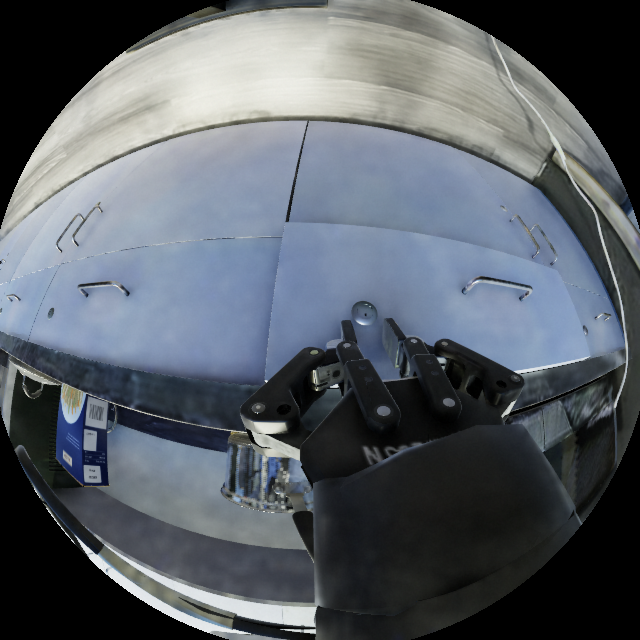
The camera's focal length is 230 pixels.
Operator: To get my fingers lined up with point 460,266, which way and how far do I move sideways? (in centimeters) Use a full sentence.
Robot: Compared with the fingertips, point 460,266 sits off to the side by 12.6 cm right.
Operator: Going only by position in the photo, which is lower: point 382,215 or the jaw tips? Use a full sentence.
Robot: The jaw tips are lower in the photo.
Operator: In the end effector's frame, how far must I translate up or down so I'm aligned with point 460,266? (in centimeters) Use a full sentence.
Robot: In the gripper's frame, the vertical correction needed to align with point 460,266 is 4.3 cm up.
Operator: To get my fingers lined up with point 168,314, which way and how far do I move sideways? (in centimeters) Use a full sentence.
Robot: Compared with the fingertips, point 168,314 sits off to the side by 19.4 cm left.
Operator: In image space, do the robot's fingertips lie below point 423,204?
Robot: Yes.
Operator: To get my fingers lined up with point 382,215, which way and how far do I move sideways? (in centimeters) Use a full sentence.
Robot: Compared with the fingertips, point 382,215 sits off to the side by 5.2 cm right.
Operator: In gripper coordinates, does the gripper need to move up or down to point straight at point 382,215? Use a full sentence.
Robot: To aim directly at point 382,215, the end effector must shift, in its own frame, up.
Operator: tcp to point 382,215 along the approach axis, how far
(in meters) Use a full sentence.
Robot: The forward offset of point 382,215 from the gripper's fingertips along the gripper's axis is 0.165 m.
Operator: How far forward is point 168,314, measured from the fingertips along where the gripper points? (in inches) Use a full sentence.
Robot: Counting only the direction the gripper points, point 168,314 is ahead of the jaw tips by 1.4 in.
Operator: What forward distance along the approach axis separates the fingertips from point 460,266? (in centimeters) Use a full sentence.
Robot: Only counting the approach direction, point 460,266 is forward of the fingertip plane by 7.3 cm.
